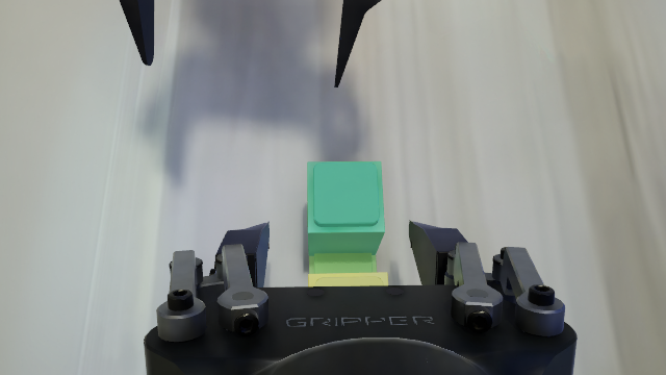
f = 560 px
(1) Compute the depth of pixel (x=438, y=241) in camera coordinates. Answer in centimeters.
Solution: 18.7
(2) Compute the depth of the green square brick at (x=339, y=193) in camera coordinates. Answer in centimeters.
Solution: 22.9
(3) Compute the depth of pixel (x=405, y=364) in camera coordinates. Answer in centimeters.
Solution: 8.6
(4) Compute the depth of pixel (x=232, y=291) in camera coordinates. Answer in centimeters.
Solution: 12.7
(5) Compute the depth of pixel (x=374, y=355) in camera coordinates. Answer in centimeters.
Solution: 8.8
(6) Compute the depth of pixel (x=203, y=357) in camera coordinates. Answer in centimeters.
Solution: 11.1
